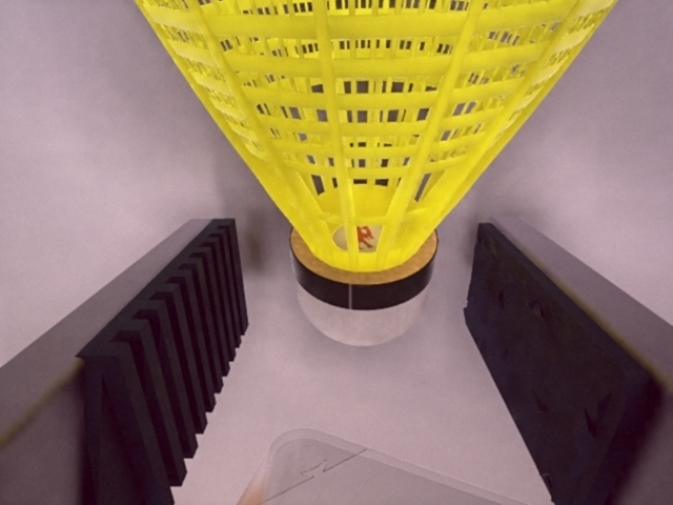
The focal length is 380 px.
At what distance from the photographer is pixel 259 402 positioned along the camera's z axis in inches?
4.24

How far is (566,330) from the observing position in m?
0.042

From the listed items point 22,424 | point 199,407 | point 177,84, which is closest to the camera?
point 22,424

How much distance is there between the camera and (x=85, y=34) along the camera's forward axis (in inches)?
2.80

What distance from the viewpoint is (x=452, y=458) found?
11.3cm

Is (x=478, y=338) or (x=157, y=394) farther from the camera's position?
(x=478, y=338)

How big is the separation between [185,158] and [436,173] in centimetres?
5.2

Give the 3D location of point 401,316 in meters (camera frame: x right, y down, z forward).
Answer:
(0.011, 0.011, 0.065)

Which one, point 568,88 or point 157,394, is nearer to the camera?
point 157,394

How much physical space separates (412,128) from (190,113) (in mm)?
58

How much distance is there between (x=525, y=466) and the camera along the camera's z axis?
0.114 m

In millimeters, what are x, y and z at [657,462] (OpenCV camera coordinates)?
(27, 18, 32)

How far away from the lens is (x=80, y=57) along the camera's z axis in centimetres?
7.3

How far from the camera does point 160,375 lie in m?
0.043

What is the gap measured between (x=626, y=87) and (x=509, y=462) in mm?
103

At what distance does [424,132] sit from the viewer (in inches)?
1.36

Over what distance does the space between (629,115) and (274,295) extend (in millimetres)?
84
